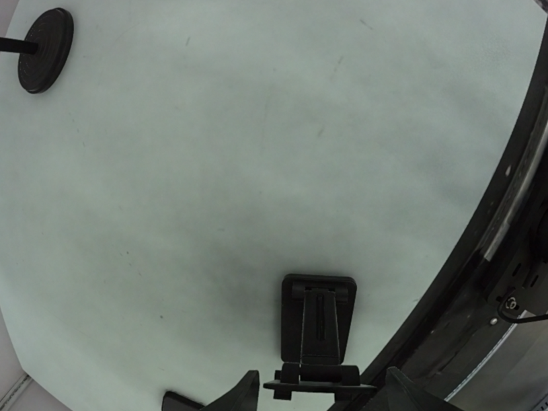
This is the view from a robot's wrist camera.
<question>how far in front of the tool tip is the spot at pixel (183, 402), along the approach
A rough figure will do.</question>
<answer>About 16cm</answer>
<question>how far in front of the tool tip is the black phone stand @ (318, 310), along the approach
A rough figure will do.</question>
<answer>About 5cm</answer>
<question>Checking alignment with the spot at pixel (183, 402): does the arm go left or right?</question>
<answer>Left</answer>
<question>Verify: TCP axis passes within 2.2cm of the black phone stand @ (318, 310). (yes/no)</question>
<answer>No</answer>
